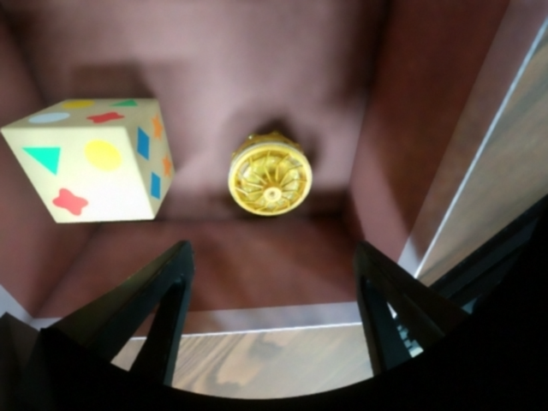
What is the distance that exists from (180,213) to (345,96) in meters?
0.140

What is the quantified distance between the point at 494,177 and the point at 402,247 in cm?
14.1

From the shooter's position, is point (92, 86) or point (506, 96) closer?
point (506, 96)

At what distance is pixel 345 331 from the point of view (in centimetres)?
32.1

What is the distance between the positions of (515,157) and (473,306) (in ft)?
0.451

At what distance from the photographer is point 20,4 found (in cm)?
12.1

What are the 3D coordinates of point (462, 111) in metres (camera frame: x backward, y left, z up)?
(-0.088, -0.064, 0.032)

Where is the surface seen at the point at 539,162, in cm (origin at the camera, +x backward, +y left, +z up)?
(-19.8, -20.3, 3.3)

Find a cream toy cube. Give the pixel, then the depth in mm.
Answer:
[116,163], 117 mm

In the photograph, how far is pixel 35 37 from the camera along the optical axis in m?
0.128

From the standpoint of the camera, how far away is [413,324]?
2.54 inches

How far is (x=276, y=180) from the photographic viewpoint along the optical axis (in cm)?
15.0

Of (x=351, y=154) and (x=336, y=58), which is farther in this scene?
(x=351, y=154)

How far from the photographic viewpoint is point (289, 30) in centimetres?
13.5

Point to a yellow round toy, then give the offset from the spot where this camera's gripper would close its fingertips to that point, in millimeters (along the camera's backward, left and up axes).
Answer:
[265, 181], offset (-42, 4, 33)

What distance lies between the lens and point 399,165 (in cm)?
12.6

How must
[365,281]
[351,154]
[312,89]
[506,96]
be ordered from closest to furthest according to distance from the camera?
[506,96], [365,281], [312,89], [351,154]

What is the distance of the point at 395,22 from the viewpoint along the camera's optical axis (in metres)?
0.126
